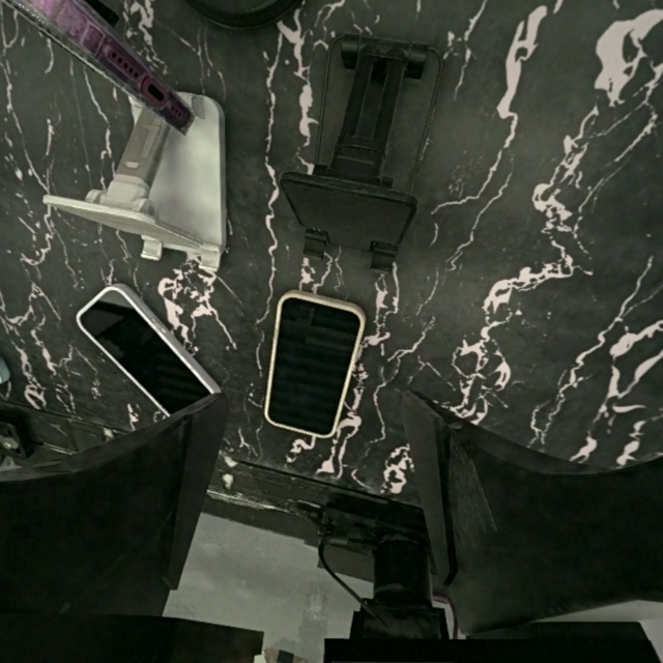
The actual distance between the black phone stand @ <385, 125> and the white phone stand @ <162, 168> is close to 174 mm.
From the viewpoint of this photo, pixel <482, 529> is 79 mm away.
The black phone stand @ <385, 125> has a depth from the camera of 169 mm.
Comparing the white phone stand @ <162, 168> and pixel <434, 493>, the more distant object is the white phone stand @ <162, 168>.
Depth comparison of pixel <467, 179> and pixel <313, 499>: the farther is pixel <313, 499>.
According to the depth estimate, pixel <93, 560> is 70 mm from the camera.
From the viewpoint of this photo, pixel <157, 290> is 305 mm away.
